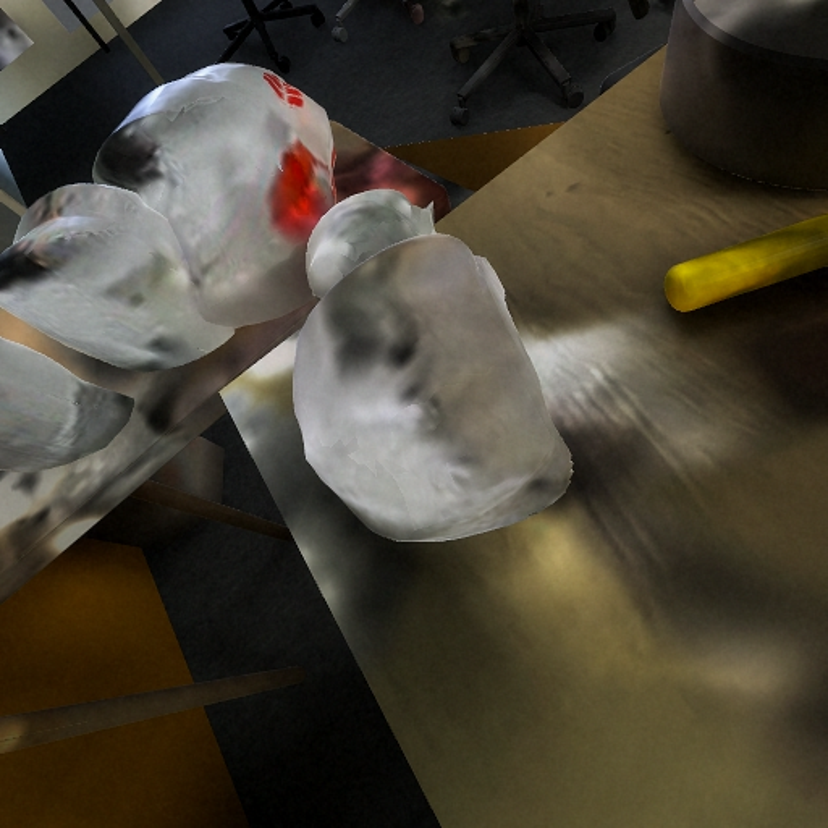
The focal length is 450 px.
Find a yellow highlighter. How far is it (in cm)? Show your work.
Position in the image: (701, 283)
Edge pixels: (742, 242), (758, 288)
Apparent size = sqrt((758 - 742)^2 + (288 - 242)^2) = 49 px
Actual size ≈ 1.7 cm
Distance = focal length * actual size / apparent size = 450 * 1.7 / 49 = 15.6 cm
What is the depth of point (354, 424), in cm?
13.8
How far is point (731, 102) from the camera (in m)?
0.173
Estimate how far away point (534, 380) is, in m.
0.144
